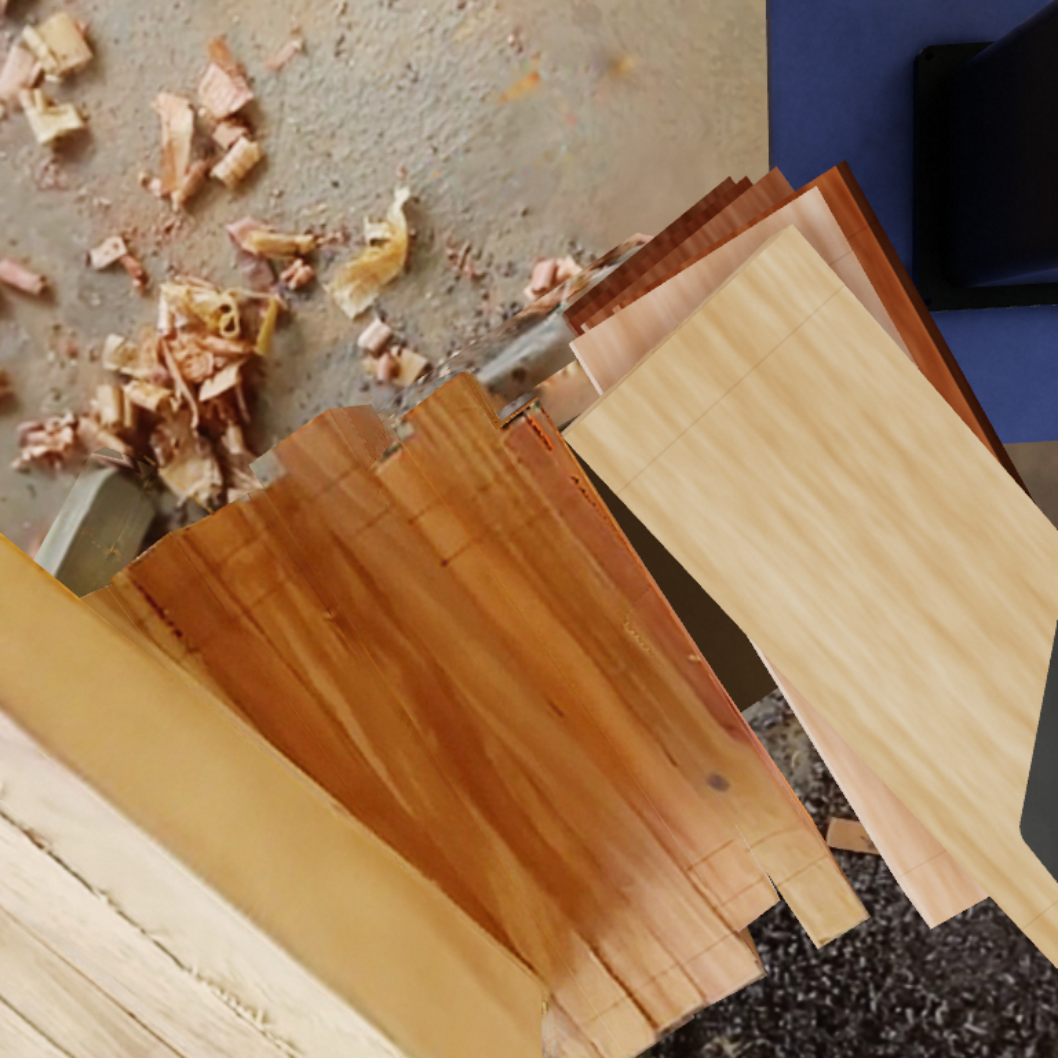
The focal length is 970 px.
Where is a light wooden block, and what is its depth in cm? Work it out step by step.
Pixel: (863, 566)
Endpoints: (807, 701), (1028, 495)
Size in the image = √((1028 − 807)² + (701 − 495)²) = 302 px
True size ≈ 7.4 cm
Depth = focal length × true size / size in the image = 970 × 7.4 / 302 = 23.8 cm
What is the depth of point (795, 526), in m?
0.24
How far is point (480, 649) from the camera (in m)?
0.31
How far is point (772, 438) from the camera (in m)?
0.24
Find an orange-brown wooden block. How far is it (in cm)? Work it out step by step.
Pixel: (324, 478)
Endpoints: (304, 425), (684, 1023)
Size in the image = √((684 − 304)² + (1023 − 425)²) = 709 px
True size ≈ 23.8 cm
Depth = focal length × true size / size in the image = 970 × 23.8 / 709 = 32.6 cm
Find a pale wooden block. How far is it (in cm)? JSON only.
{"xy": [120, 948], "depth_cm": 25.0}
